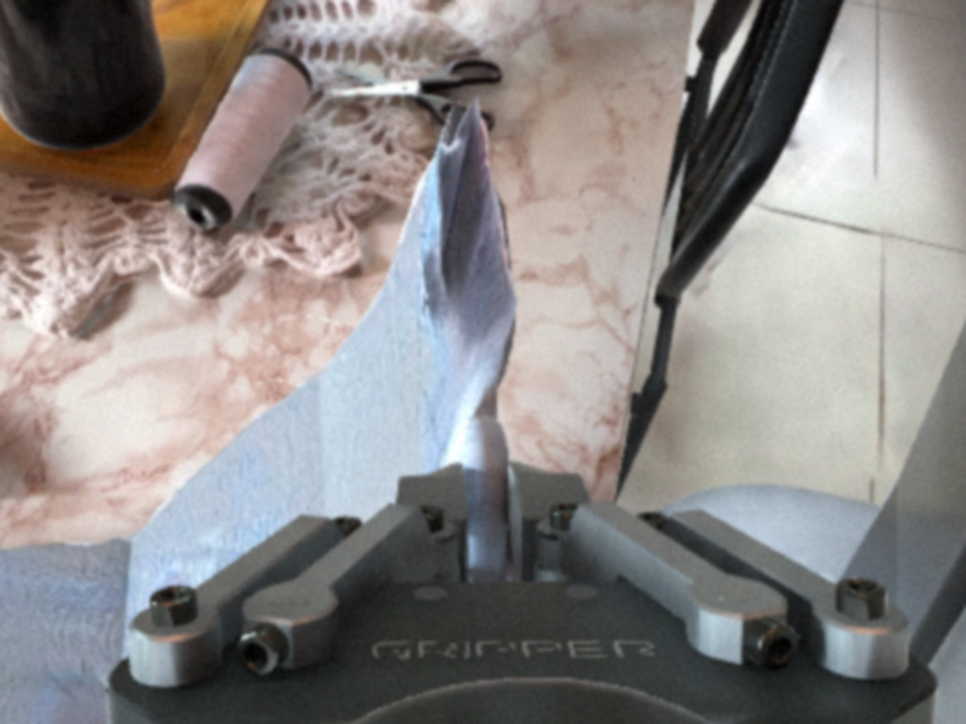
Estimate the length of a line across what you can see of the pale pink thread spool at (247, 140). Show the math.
Real size ≈ 4.6 cm
Edges: (211, 119), (273, 156)
Size in the image = √((273 - 211)² + (156 - 119)²) = 72 px
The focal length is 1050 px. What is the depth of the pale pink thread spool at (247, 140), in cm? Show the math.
Distance = focal length · real size / size in the image = 1050 · 4.6 / 72 = 67.1 cm
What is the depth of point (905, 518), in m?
0.748
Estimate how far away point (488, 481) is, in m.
0.217
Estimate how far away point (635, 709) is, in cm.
8.9
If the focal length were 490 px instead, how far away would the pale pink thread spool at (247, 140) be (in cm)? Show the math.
Distance = focal length · real size / size in the image = 490 · 4.6 / 72 = 31.3 cm
